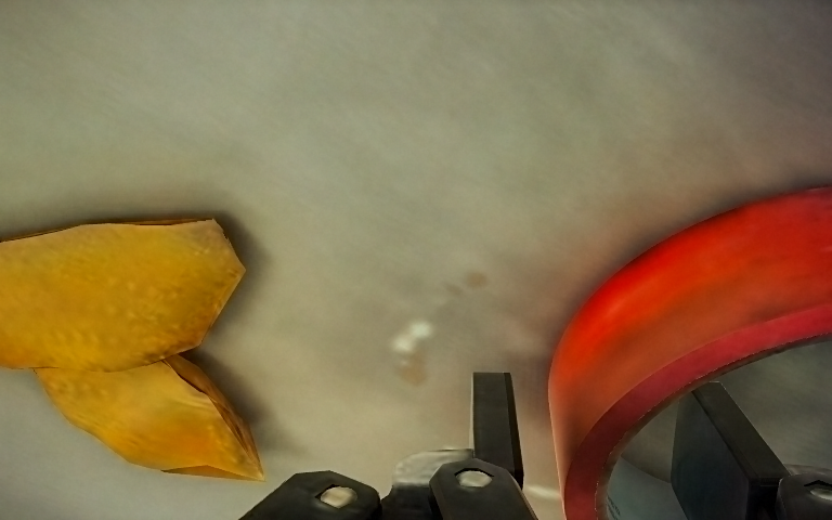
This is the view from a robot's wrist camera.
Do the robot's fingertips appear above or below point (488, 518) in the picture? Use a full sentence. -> The robot's fingertips appear above point (488, 518) in the picture.
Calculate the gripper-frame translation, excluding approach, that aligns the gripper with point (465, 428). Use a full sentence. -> Getting the TCP in line with point (465, 428) takes 2.2cm to the left and 1.0cm down.
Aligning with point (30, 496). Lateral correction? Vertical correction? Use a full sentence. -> Aligning the claw with point (30, 496) in the tool frame takes 12.1cm to the left and 3.5cm down.
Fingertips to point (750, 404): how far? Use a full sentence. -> Measured from the fingertips, point (750, 404) is 3.6cm away.
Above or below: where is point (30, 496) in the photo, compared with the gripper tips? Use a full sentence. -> Point (30, 496) appears below the gripper tips in the photo.
